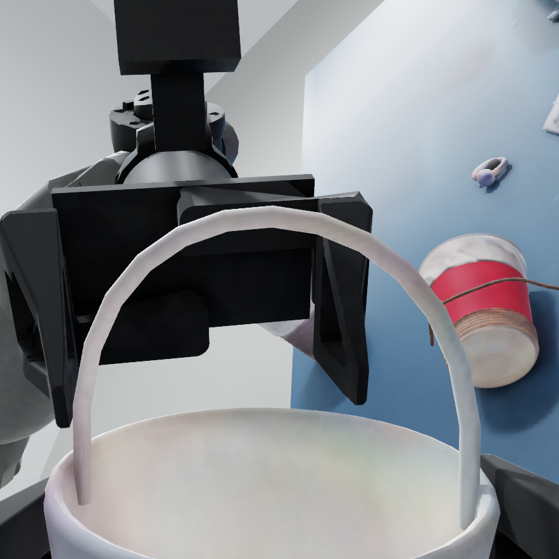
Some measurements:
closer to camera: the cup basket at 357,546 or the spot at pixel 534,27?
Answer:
The cup basket at 357,546.
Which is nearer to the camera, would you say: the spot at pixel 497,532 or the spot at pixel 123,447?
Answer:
Going with the spot at pixel 497,532.
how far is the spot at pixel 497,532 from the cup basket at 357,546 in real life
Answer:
I'd say 43 mm.
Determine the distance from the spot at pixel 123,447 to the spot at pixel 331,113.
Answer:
roughly 1103 mm
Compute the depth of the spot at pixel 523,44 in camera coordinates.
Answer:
818 mm.
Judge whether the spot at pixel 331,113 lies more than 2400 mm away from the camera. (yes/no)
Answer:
no
